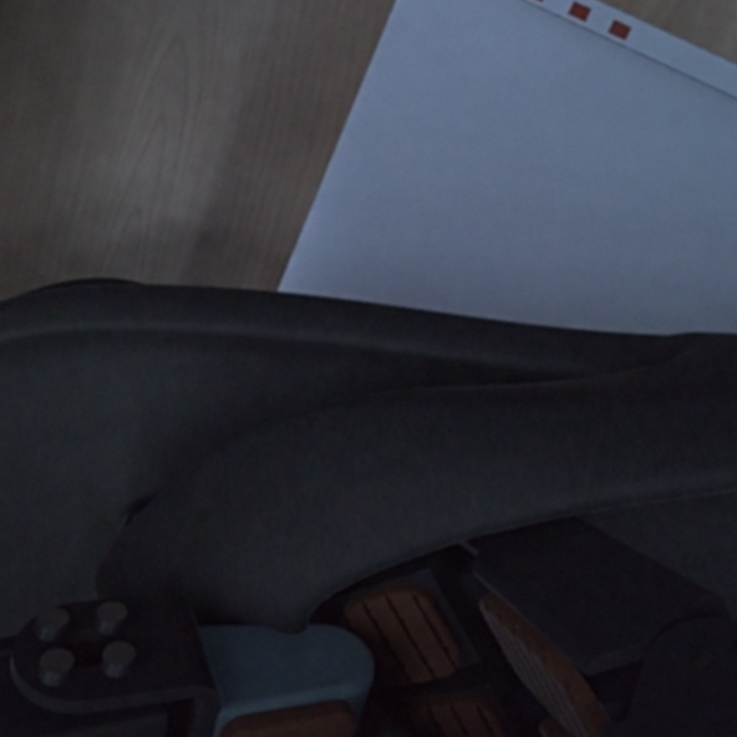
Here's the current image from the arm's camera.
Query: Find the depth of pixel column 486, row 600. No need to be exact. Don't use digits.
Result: Eleven centimetres
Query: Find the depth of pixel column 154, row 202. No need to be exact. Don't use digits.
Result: Forty-five centimetres
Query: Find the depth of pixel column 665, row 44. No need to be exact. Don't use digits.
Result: Twenty-four centimetres
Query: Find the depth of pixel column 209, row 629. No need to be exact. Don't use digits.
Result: Twelve centimetres
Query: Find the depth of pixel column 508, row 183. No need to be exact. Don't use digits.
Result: Twenty-six centimetres
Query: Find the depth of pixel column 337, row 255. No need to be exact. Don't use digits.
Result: Twenty-seven centimetres
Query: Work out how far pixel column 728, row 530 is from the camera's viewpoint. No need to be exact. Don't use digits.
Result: Sixteen centimetres
